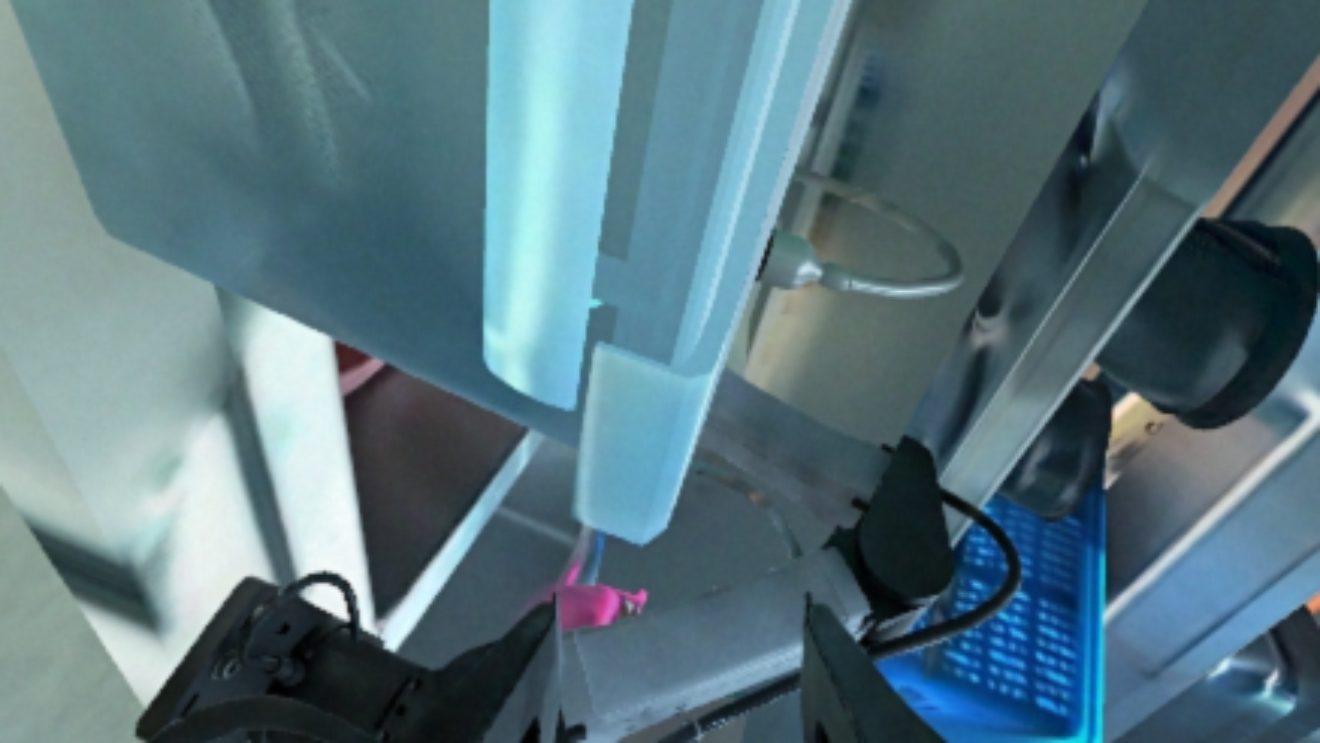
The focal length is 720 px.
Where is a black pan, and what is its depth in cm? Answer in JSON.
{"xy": [1239, 391], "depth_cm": 58.3}
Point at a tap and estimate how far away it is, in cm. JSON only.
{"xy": [789, 258], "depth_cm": 52.5}
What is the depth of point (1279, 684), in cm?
76.4
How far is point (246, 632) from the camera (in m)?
0.303
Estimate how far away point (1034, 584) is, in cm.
78.3
